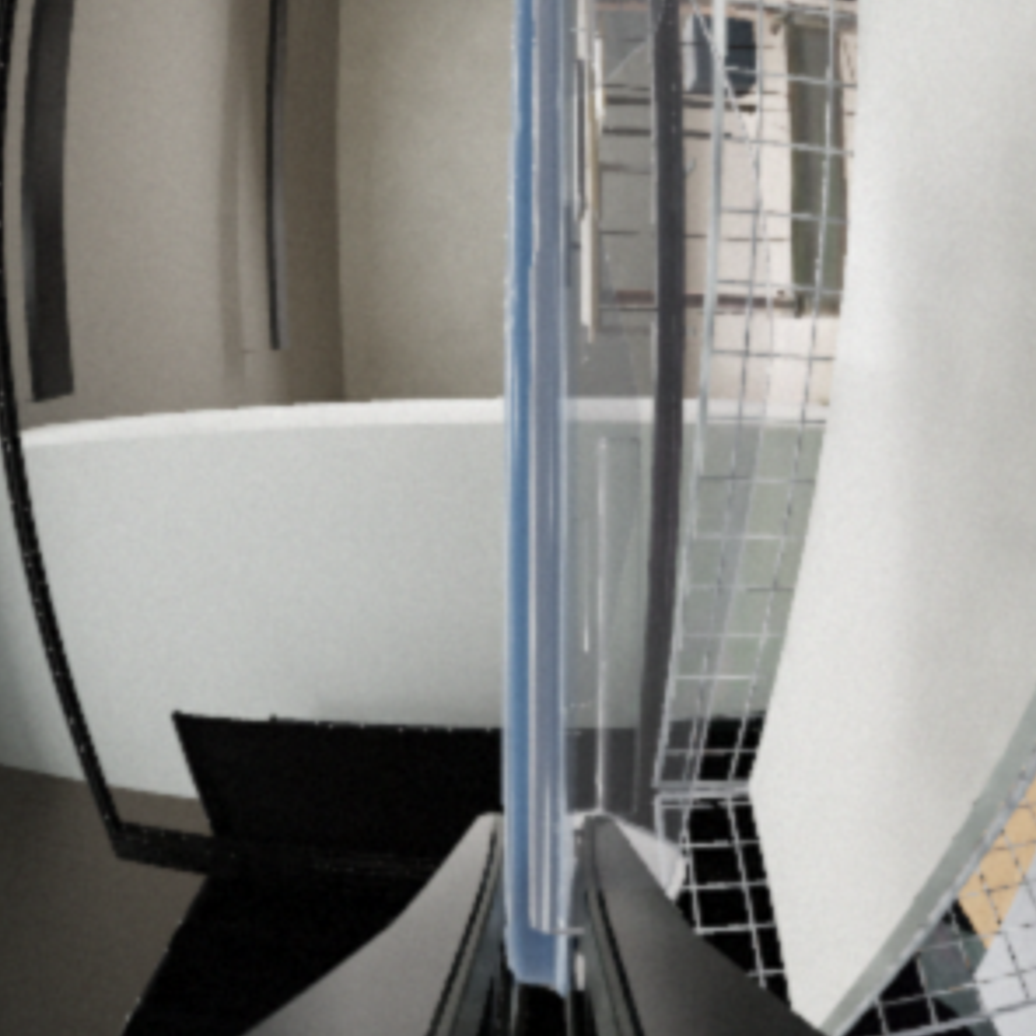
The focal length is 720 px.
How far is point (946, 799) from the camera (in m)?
0.154
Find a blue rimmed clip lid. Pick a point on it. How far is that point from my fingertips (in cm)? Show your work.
Where the fingertips would meet: at (539, 854), depth: about 9.4 cm
Blue rimmed clip lid: at (638, 246), depth: about 7.2 cm
Forward = object depth - fingertip depth = 7.2 - 9.4 = -2.2 cm
Right of the fingertips: about 1.0 cm
Down from the fingertips: about -7.5 cm
Distance = sqrt(forward^2 + right^2 + down^2) = sqrt((-2.2)^2 + 1.0^2 + (-7.5)^2) = 7.9 cm
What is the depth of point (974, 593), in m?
0.149
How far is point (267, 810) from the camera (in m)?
1.338
